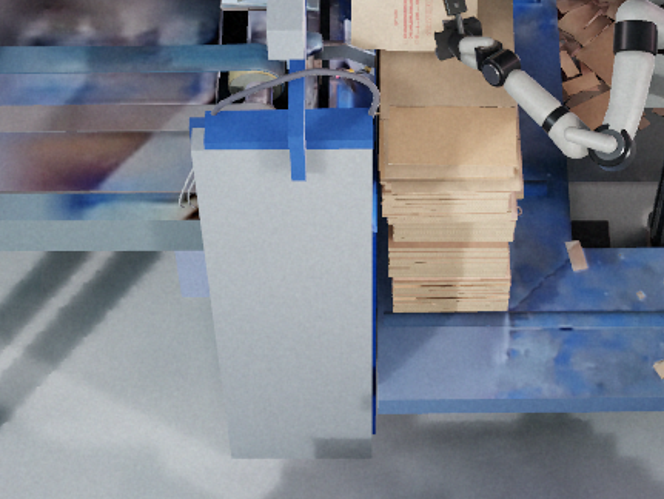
> How far is the grey hose at x=296, y=76 from me, looking through this camera? Answer in a sentence.
The grey hose at x=296, y=76 sits 3.87 meters from the camera.
> does the spot at x=416, y=76 exceed 2 meters in distance from the camera
yes
> From where this photo was taken, how far away is the spot at x=211, y=205? Answer in a sentence.
From where the picture was taken, the spot at x=211, y=205 is about 4.13 meters away.
> how far is it the brown cardboard sheet at x=418, y=171 to the spot at x=416, y=76
Answer in a sentence.
The distance of the brown cardboard sheet at x=418, y=171 from the spot at x=416, y=76 is about 0.25 meters.
